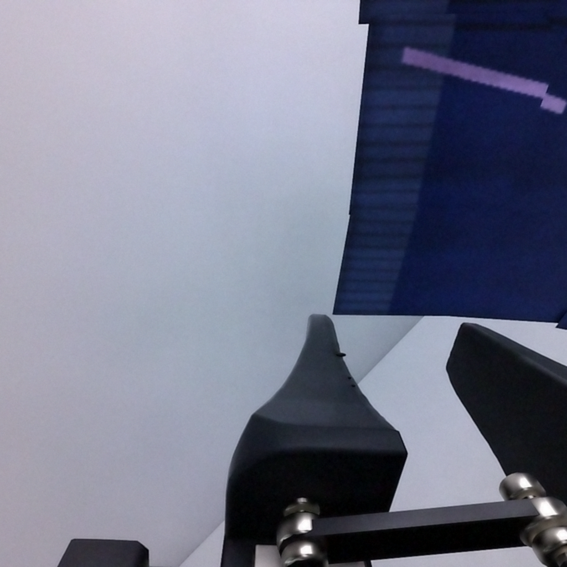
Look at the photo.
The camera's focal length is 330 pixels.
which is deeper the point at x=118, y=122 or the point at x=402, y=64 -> point at x=118, y=122
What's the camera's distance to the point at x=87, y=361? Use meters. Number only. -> 0.506
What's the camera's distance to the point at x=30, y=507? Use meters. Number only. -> 0.589
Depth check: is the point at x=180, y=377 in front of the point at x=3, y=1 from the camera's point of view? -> no
